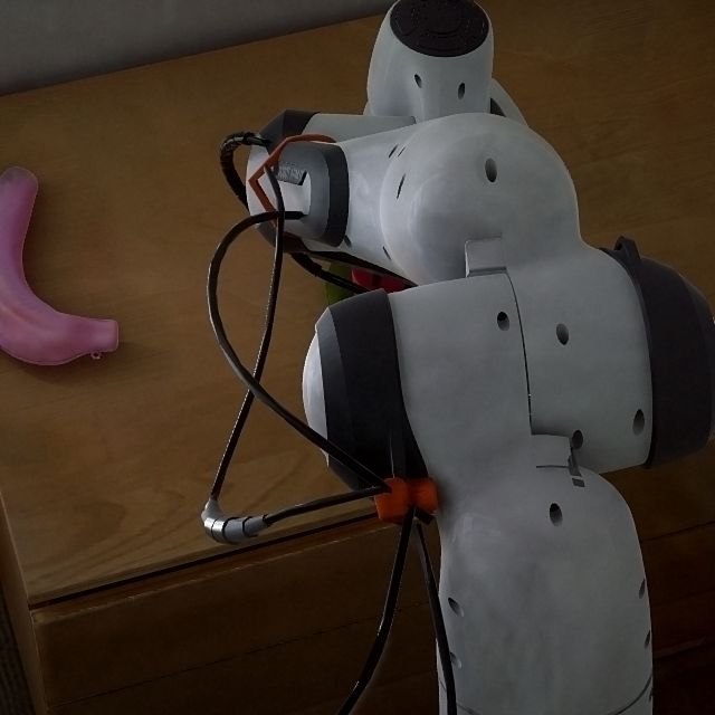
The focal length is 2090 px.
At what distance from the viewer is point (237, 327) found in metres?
1.777

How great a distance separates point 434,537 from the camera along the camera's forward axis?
1.805 m

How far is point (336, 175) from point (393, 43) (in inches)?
8.29

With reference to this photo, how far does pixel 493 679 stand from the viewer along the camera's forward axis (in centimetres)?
101.8

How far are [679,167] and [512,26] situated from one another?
0.692ft

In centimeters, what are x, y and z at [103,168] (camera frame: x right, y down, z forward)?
(-22.5, -16.7, 184.4)

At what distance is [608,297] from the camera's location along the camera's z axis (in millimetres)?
1056

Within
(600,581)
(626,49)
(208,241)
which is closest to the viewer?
(600,581)

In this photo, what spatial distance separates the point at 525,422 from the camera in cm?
103.7

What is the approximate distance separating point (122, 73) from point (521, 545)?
1008 millimetres

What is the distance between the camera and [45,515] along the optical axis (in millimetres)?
1681

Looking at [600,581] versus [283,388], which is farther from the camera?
[283,388]

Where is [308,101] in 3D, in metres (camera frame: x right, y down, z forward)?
(-0.044, -0.233, 1.895)

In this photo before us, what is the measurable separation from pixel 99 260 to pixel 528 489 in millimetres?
856

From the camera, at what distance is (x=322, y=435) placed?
41.83 inches

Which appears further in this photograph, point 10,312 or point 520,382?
point 10,312

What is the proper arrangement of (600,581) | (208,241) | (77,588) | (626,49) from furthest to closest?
(626,49) > (208,241) > (77,588) > (600,581)

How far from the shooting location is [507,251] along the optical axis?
1090 mm

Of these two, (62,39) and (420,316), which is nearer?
(420,316)

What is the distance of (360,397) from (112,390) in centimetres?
73.3

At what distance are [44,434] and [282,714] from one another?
585mm

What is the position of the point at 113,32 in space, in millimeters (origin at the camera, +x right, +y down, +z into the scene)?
(-216, -287, 1846)

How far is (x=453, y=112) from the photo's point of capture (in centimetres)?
141.9
